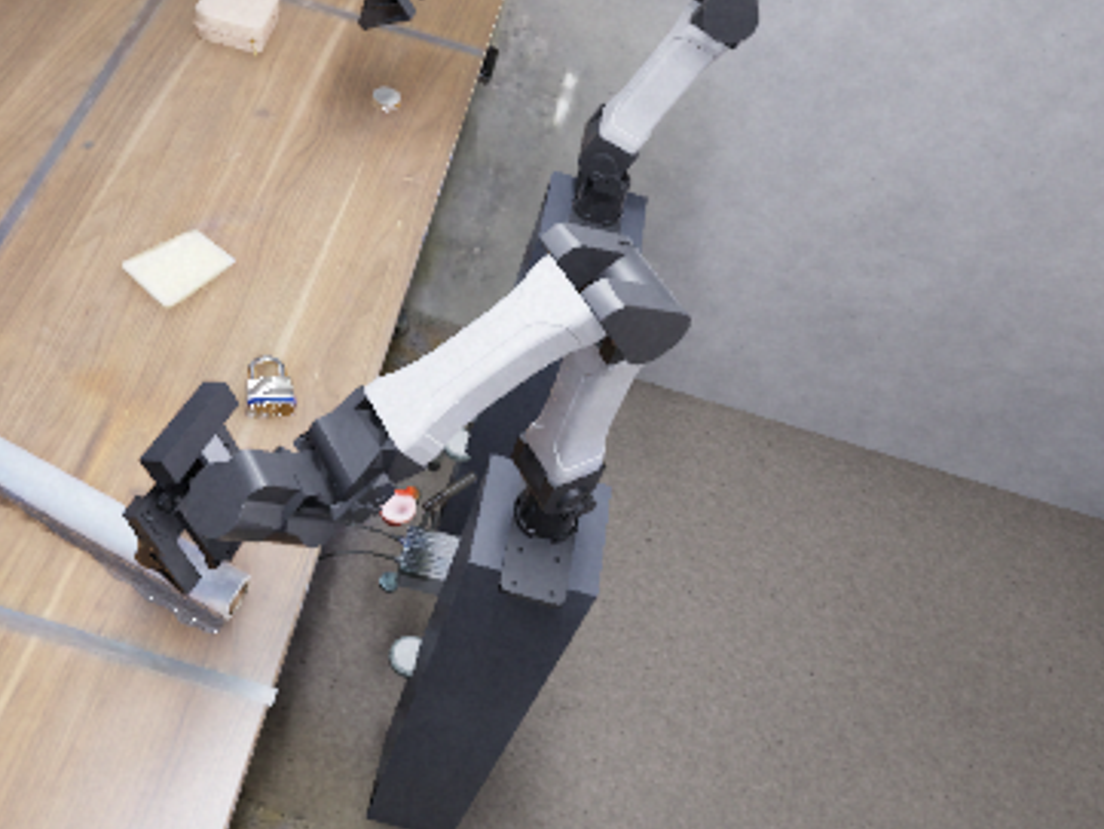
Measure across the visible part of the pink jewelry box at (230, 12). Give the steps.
Real span: about 11.3 cm
Edges: (196, 3), (274, 24)
Apparent span = sqrt((274 - 196)^2 + (24 - 3)^2) = 81 px
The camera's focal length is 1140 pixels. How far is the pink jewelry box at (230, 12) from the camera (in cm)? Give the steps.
Distance from the camera = focal length * real span / apparent span = 1140 * 11.3 / 81 = 159.0 cm
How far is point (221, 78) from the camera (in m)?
1.584
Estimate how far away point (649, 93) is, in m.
1.375
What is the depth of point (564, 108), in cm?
205.7
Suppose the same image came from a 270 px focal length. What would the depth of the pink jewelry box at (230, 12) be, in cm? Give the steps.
Distance from the camera = focal length * real span / apparent span = 270 * 11.3 / 81 = 37.7 cm
